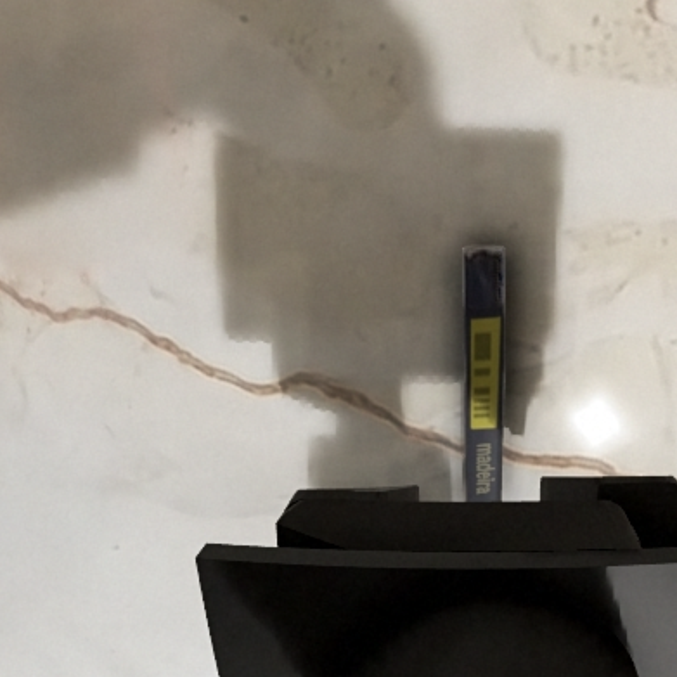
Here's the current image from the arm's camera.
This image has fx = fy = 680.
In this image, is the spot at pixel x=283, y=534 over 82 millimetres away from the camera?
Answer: yes
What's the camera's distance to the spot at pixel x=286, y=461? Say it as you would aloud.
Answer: two hundred fifty millimetres
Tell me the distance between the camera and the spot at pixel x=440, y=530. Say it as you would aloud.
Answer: one hundred twenty-five millimetres
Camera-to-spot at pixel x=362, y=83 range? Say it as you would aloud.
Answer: two hundred three millimetres
